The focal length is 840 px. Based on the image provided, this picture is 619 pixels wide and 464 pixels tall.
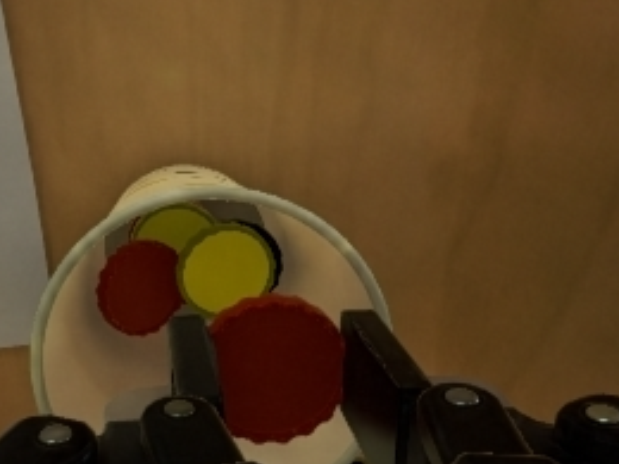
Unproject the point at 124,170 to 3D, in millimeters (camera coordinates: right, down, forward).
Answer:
(-67, -23, 296)

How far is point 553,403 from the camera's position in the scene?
353 millimetres

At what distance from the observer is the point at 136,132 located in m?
0.294

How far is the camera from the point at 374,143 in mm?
311

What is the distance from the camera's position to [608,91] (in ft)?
1.057

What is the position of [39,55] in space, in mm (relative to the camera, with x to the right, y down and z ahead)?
(-93, -62, 280)

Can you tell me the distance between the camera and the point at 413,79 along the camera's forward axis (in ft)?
1.010

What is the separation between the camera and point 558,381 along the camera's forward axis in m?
0.351

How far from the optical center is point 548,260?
0.336 meters

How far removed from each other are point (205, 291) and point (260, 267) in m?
0.019

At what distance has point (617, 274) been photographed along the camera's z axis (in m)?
0.342
